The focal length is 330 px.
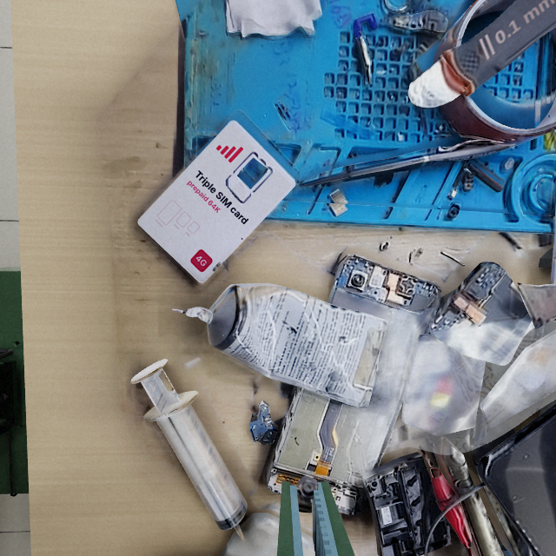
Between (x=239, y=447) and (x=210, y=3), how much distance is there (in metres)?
0.285

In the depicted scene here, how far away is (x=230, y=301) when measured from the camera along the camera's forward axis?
0.176 m

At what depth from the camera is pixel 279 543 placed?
0.365 feet

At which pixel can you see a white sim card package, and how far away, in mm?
[196, 232], 202 mm

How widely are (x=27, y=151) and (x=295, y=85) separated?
0.564 feet

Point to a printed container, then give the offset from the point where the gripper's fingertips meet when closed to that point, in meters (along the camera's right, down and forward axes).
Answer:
(345, 345), offset (0.029, -0.063, 0.054)

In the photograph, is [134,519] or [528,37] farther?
[134,519]

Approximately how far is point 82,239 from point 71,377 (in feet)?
0.298

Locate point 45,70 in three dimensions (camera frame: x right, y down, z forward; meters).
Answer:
(-0.142, -0.127, 0.199)

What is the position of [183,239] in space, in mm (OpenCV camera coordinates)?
(-58, -24, 201)

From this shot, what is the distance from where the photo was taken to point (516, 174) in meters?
0.216

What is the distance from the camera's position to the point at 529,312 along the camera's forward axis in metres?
0.194

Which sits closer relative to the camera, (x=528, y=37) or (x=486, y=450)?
(x=528, y=37)

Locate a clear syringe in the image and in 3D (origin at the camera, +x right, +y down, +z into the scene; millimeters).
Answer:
[229,505], at (-30, 142, 204)

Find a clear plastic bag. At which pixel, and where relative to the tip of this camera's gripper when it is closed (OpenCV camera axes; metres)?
[493,398], offset (0.117, -0.033, 0.048)

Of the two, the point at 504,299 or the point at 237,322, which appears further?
the point at 504,299

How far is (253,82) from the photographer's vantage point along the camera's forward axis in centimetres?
20.3

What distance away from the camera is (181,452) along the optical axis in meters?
0.198

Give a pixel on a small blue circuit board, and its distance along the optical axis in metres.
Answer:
(261, 430), 0.218 metres

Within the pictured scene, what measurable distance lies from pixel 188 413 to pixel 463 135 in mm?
247

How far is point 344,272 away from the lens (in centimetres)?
21.0

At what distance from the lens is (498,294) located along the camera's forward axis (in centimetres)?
20.1
